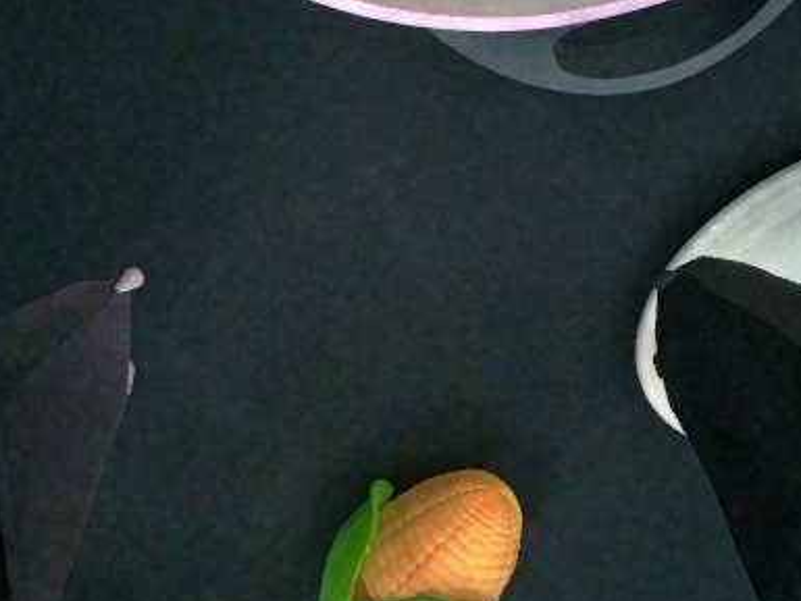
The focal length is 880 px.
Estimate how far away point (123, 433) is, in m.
0.224
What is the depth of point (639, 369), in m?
0.207
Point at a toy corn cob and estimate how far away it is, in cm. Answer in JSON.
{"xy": [398, 585], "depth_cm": 21.7}
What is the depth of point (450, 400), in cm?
22.5
